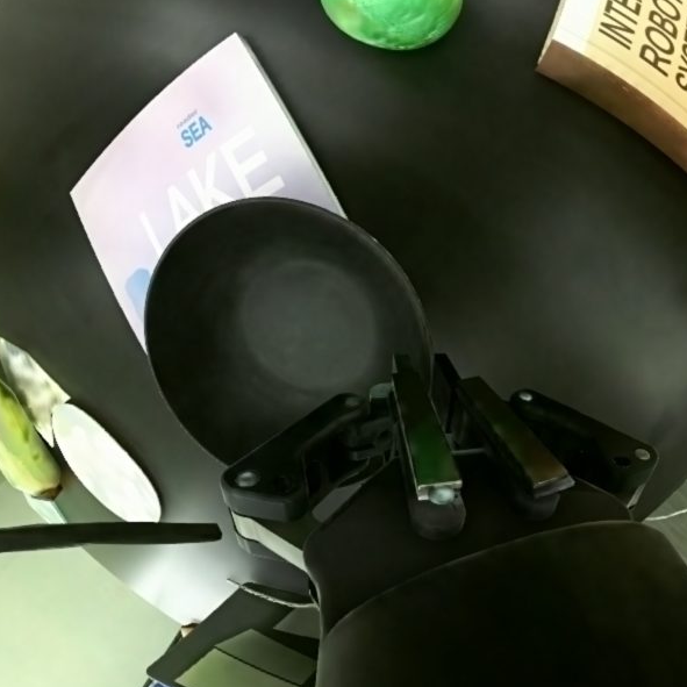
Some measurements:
**Question:** I want the one farther from the camera, pixel (301, 457) or the white oval plate located at (116, 487).
**Answer:** the white oval plate located at (116, 487)

**Question:** How far from the camera would you say pixel (298, 545) is?
**Answer:** 7.3 centimeters

**Question:** How far from the camera would you say pixel (453, 631) is?
**Answer:** 3.0 centimeters

**Question:** Pixel (273, 513) or pixel (573, 353): which one is nearer the camera?
**Answer:** pixel (273, 513)

**Question:** Is the gap between the camera and pixel (344, 138) smaller than 10 centimeters? Yes or no?
**Answer:** no

**Question:** Report the depth value at pixel (606, 241).
**Answer:** 17.9 centimeters

